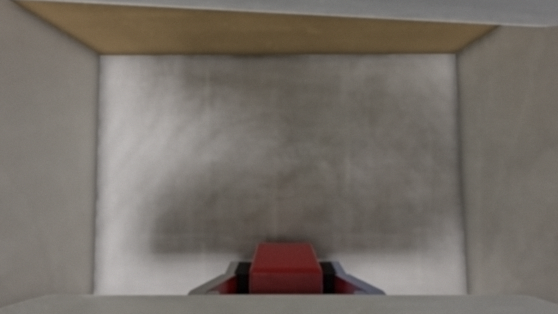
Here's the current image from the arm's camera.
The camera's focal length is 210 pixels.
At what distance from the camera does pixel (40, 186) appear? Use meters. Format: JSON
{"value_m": 0.113}

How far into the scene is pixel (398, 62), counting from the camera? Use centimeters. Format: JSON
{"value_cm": 15.3}

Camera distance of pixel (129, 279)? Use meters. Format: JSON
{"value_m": 0.147}

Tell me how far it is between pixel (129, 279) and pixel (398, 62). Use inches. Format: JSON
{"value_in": 9.9}

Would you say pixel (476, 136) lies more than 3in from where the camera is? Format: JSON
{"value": true}

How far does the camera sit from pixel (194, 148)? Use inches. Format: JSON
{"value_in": 5.9}

